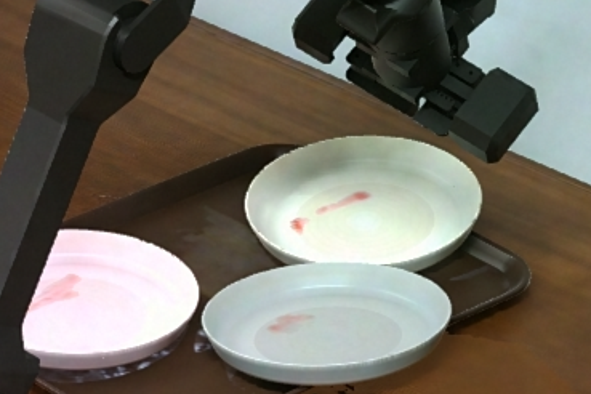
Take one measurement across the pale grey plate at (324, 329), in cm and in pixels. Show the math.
True size: about 18.2 cm
Edges: (203, 324), (448, 324)
Size in the image = 448 - 203 = 245 px
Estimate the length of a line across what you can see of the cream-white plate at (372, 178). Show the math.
True size: about 18.4 cm
Edges: (246, 196), (480, 208)
Size in the image = sqrt((480 - 246)^2 + (208 - 196)^2) = 234 px
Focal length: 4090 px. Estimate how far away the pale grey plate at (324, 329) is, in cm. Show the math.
Distance from the camera = focal length * true size / size in the image = 4090 * 18.2 / 245 = 303.8 cm
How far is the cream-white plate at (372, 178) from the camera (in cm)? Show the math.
Distance from the camera = focal length * true size / size in the image = 4090 * 18.4 / 234 = 321.6 cm
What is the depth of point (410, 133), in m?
3.37
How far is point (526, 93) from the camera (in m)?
2.94
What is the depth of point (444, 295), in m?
3.05
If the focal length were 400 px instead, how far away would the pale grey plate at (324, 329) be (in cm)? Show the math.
Distance from the camera = focal length * true size / size in the image = 400 * 18.2 / 245 = 29.7 cm
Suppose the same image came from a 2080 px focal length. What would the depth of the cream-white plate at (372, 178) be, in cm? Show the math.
Distance from the camera = focal length * true size / size in the image = 2080 * 18.4 / 234 = 163.6 cm
